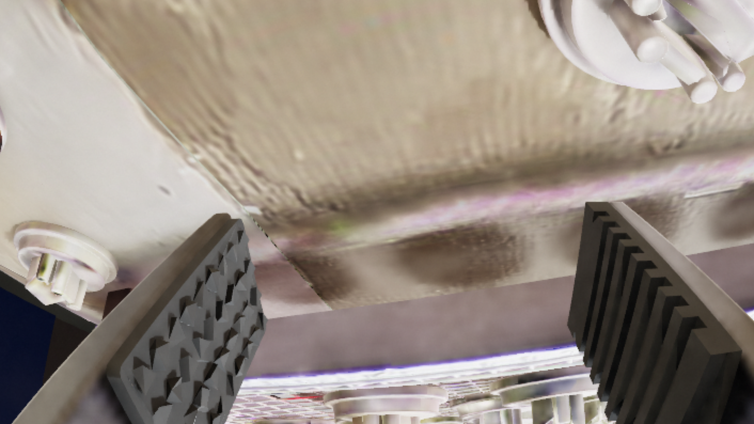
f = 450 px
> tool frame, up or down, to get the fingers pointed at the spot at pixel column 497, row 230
down
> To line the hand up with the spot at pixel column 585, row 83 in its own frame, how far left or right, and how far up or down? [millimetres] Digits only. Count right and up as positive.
51, 26
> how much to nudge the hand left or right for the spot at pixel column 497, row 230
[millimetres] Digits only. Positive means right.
35
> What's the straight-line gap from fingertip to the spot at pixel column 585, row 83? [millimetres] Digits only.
91
